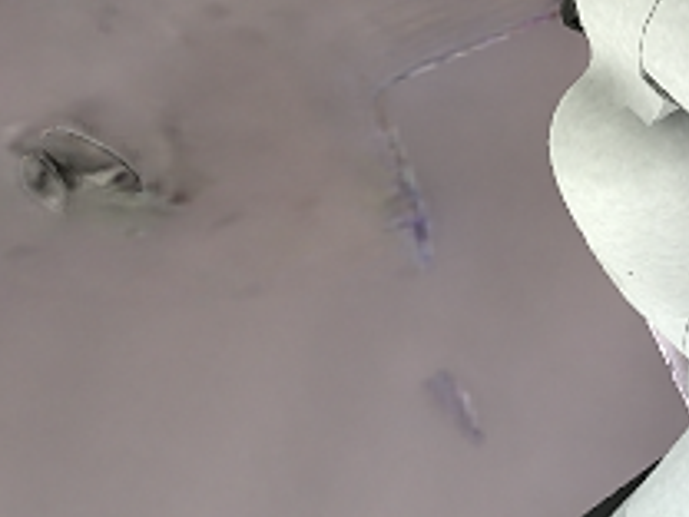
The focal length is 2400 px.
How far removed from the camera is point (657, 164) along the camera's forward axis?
1.28m

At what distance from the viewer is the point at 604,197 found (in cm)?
129.2

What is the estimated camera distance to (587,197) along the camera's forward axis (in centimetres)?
129.9

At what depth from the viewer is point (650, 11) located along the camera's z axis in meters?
1.24

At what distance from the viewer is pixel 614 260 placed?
1.36 meters
